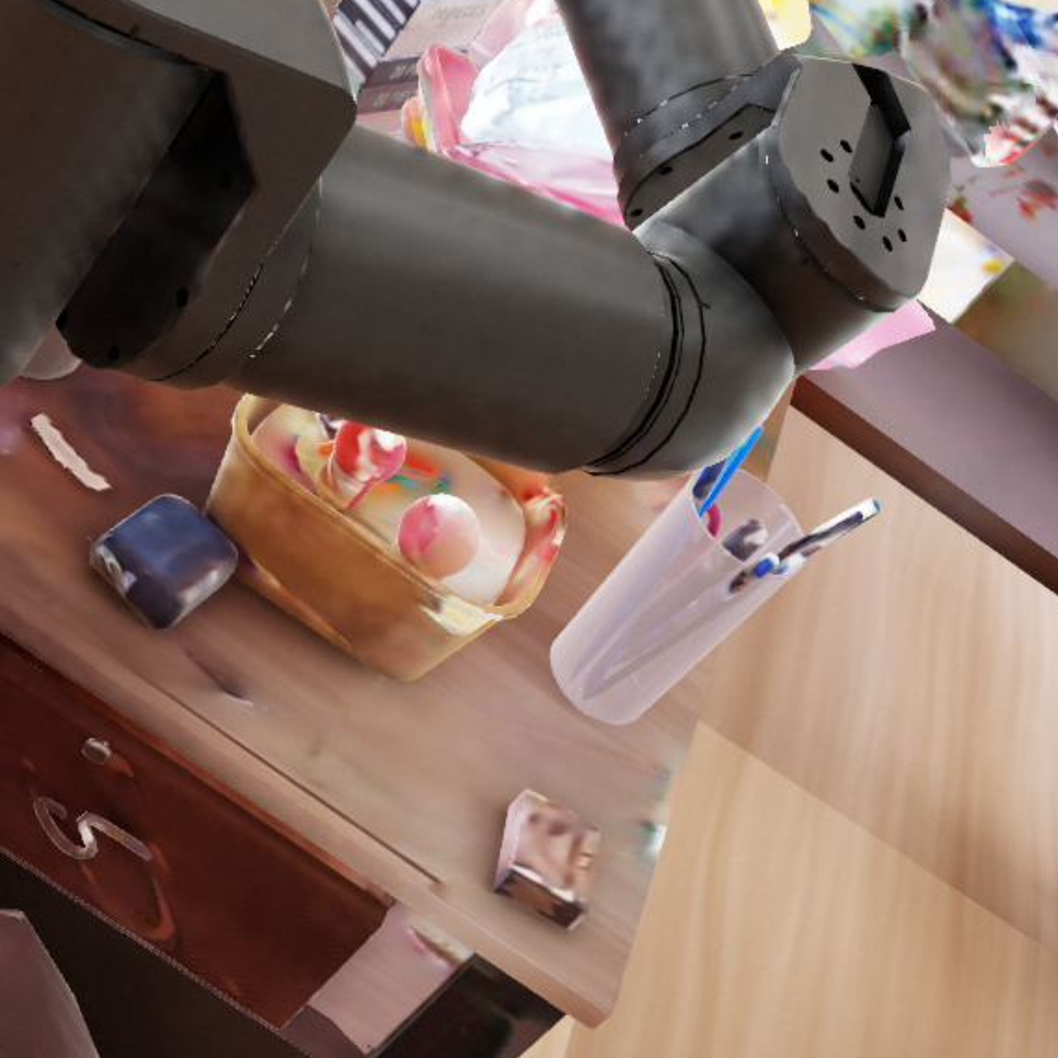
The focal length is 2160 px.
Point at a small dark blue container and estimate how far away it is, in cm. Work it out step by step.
Location: (166, 553)
Endpoints: (126, 519), (206, 598)
Apparent span = sqrt((206 - 126)**2 + (598 - 519)**2) = 112 px
True span ~ 5.3 cm
Distance = focal length * true span / apparent span = 2160 * 5.3 / 112 = 102.2 cm
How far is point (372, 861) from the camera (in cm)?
101.4
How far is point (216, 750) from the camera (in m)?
1.000
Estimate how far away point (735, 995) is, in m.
2.196
